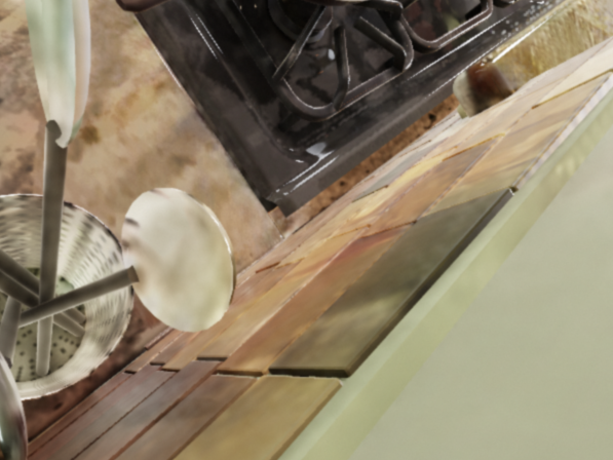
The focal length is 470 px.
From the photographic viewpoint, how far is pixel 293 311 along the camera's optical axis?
211mm

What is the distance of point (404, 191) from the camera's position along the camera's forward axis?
300 mm

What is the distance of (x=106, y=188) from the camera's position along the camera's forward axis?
382 mm

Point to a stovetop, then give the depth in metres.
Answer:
[257, 48], 0.457 metres

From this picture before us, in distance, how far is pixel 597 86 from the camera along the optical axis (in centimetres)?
24.5

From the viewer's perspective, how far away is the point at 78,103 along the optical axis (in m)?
0.129

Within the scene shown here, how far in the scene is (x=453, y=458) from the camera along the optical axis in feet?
0.301

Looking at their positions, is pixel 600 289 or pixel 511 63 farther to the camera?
pixel 511 63

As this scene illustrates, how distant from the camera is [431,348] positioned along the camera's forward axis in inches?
5.22

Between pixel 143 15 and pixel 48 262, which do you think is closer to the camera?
pixel 48 262

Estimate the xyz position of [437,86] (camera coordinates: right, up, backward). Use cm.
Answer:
(17.0, 18.6, -61.9)

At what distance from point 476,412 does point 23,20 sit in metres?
0.447

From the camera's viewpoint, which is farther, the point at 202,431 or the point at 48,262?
the point at 48,262

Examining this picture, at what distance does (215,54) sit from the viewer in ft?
1.511

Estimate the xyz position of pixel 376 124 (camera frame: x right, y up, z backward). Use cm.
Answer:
(8.0, 12.3, -55.0)

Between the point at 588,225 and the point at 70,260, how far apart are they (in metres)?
0.275

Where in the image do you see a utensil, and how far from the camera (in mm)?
[59, 68], 153 mm

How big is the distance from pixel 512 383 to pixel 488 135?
22.9cm

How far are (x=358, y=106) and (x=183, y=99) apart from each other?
0.226 meters
